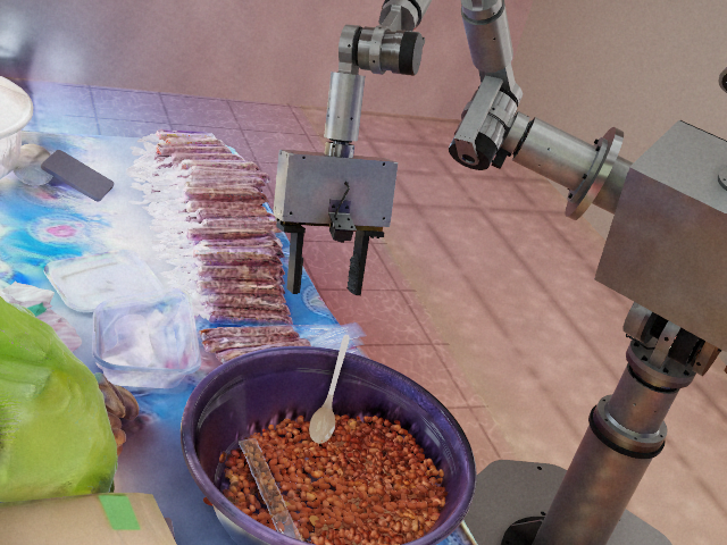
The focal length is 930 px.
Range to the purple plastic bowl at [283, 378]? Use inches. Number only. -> 47.2
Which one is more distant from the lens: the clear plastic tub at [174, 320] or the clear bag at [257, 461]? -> clear plastic tub
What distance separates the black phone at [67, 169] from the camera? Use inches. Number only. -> 62.9
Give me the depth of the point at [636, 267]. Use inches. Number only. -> 59.3
